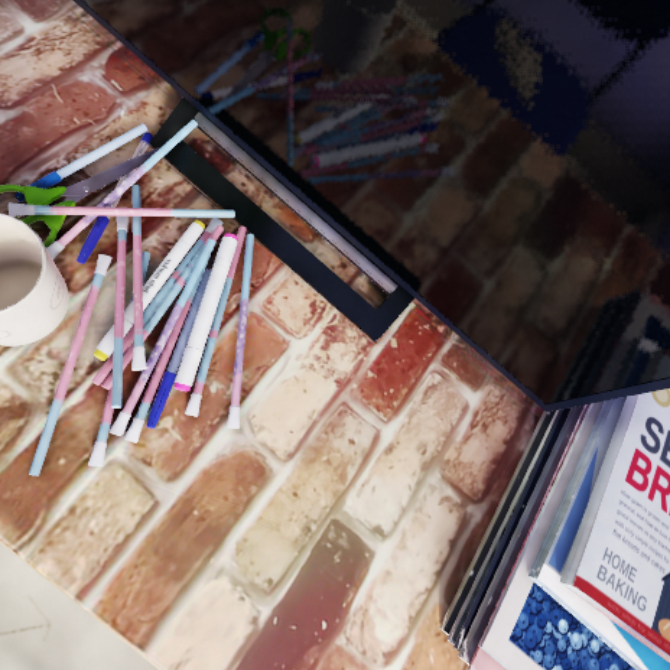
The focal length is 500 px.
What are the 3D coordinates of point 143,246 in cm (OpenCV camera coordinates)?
(-17.5, -8.3, 46.2)

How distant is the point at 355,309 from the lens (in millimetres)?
494

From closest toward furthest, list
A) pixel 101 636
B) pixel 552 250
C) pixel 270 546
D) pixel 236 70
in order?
pixel 552 250 < pixel 236 70 < pixel 270 546 < pixel 101 636

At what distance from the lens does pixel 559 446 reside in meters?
0.49

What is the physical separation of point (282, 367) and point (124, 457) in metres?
0.15

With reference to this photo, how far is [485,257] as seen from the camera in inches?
14.93

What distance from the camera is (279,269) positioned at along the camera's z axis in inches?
19.43

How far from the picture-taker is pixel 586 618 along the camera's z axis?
1.383 feet

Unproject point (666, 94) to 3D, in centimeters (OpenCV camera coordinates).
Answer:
(15.5, -11.3, 22.2)

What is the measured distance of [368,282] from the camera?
0.52 meters

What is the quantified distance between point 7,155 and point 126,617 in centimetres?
39.7

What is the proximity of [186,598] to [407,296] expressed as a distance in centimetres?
31.2

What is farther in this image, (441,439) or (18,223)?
(441,439)

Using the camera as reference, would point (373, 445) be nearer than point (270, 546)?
No

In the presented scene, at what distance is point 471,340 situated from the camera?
1.558ft

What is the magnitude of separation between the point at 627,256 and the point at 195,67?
0.37 meters

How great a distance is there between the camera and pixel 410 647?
1.453 ft
